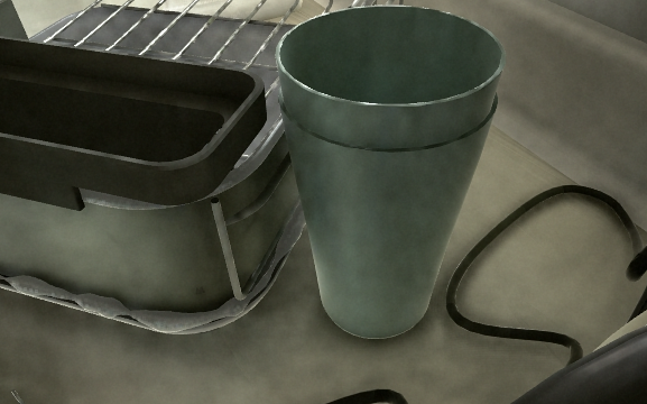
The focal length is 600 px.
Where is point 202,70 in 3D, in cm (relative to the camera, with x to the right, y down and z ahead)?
(-5.1, -5.6, 25.2)

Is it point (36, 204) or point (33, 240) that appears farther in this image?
point (33, 240)

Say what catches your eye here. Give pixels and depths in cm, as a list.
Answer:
- dish rack [116,110]: 26.6 cm
- teal cup [347,75]: 28.0 cm

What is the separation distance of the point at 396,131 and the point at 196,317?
0.125 meters

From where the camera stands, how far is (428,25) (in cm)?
26.5

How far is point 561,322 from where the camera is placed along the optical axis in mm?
311

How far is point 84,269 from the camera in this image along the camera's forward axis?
26.4 cm

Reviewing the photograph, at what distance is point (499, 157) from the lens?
0.426 m

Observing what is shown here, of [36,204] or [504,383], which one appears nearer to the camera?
[36,204]

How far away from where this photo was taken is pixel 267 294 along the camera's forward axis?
330 mm

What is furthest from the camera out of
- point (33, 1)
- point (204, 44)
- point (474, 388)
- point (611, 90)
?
point (33, 1)

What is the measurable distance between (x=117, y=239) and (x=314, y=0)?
19.53 inches

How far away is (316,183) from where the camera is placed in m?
0.238

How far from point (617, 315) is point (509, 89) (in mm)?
206

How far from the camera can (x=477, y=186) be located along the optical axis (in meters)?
0.400

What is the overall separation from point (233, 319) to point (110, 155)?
106 mm

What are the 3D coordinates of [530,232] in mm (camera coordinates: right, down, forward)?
(126, 19, 365)

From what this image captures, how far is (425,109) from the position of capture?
201 millimetres
